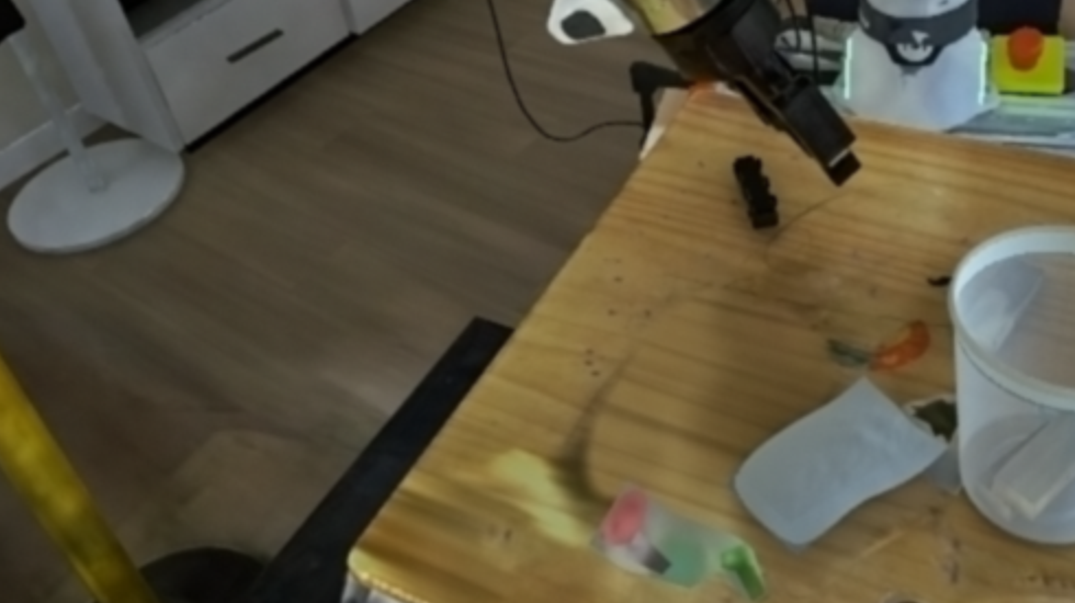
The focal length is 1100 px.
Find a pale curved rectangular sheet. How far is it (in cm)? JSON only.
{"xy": [858, 437], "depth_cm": 62.1}
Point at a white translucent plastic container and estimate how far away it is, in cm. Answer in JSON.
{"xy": [1065, 334], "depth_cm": 60.6}
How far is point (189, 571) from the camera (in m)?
1.69
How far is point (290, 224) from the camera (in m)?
2.40
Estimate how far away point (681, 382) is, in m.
0.70
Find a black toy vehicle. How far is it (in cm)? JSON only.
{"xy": [762, 215], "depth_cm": 79.7}
